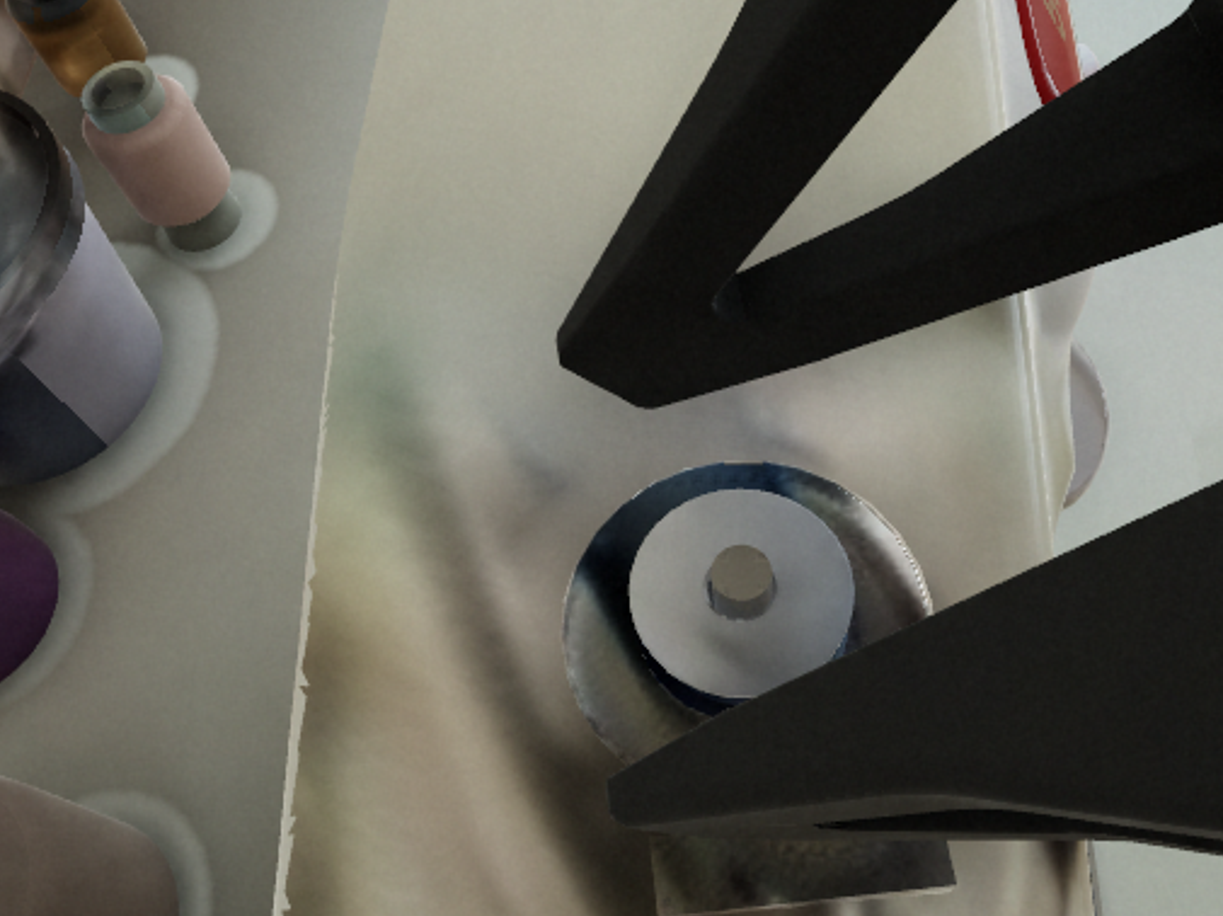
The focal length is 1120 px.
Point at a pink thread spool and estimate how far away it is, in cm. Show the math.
Location: (139, 119)
Opposite edges: (103, 68), (220, 244)
Apparent span = √((220 - 103)² + (244 - 68)²) = 211 px
True span ≈ 7.5 cm
Depth = focal length · true span / apparent span = 1120 · 7.5 / 211 = 39.8 cm
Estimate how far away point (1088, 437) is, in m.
0.301
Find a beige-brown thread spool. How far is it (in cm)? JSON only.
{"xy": [20, 876], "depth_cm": 26.9}
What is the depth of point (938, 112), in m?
0.147
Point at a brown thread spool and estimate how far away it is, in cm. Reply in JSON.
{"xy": [64, 30], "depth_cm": 44.3}
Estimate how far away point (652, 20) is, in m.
0.161
